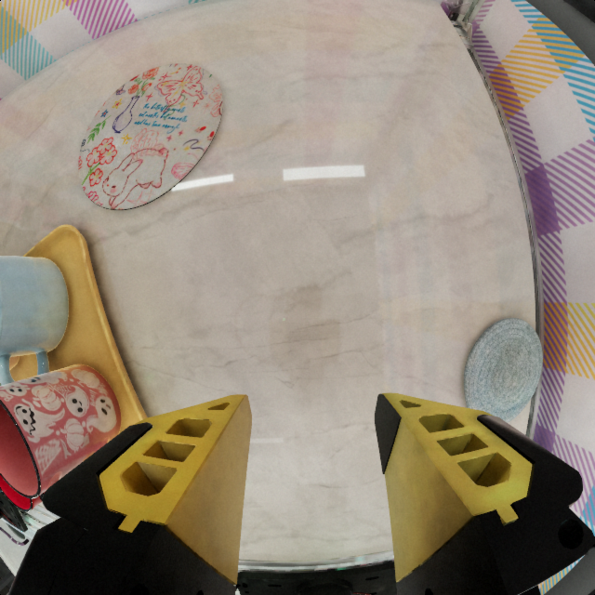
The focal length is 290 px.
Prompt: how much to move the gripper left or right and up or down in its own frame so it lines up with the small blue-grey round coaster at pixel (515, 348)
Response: Right 20.3 cm and down 6.3 cm

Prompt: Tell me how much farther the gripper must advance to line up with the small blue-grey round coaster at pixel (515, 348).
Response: Approximately 11.5 cm

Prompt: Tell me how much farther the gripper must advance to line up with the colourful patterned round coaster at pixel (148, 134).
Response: Approximately 20.4 cm

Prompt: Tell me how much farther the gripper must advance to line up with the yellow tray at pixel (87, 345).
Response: Approximately 11.4 cm

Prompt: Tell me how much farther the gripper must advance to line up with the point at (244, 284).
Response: Approximately 14.4 cm

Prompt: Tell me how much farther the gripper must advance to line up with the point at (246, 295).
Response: Approximately 14.0 cm

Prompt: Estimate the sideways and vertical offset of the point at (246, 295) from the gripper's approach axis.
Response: Left 4.9 cm and down 2.1 cm

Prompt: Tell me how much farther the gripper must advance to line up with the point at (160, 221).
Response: Approximately 16.7 cm

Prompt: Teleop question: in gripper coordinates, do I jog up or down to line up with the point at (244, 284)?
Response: Down

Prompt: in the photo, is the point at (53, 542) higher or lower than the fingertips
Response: Lower

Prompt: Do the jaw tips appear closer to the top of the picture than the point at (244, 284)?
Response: No

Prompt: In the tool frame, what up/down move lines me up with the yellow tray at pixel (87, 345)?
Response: Down 6.3 cm

